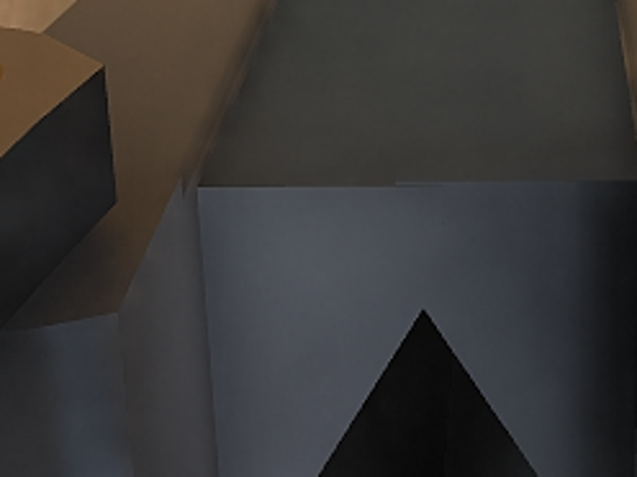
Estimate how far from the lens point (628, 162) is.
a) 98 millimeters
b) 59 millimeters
b)
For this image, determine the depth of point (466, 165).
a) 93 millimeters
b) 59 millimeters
b)
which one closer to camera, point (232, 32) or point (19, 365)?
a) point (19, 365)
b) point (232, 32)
a)
